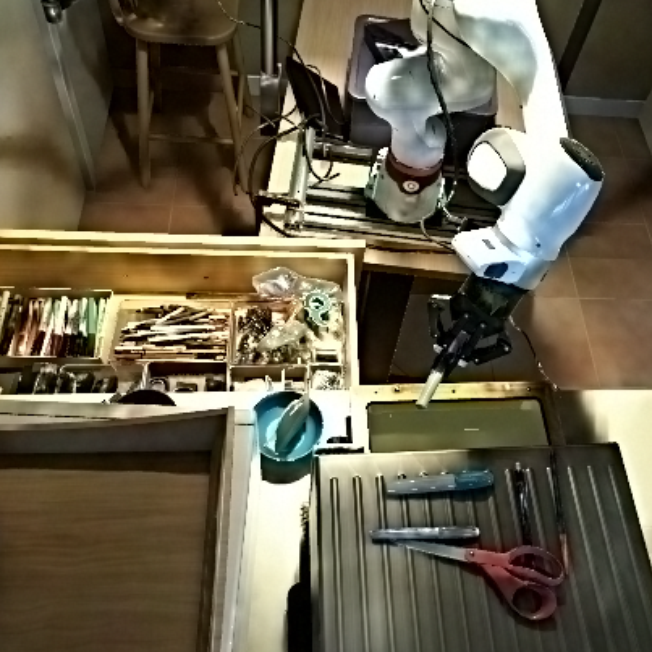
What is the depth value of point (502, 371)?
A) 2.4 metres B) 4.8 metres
A) 2.4 metres
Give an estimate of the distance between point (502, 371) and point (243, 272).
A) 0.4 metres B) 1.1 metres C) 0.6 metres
B) 1.1 metres
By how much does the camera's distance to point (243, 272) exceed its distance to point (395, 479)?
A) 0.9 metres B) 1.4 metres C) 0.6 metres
C) 0.6 metres
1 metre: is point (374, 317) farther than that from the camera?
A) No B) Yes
B) Yes
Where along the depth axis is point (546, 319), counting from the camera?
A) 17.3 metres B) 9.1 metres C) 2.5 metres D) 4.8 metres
C) 2.5 metres
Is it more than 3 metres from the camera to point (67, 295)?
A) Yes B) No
B) No
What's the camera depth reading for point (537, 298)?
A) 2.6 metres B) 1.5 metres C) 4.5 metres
A) 2.6 metres
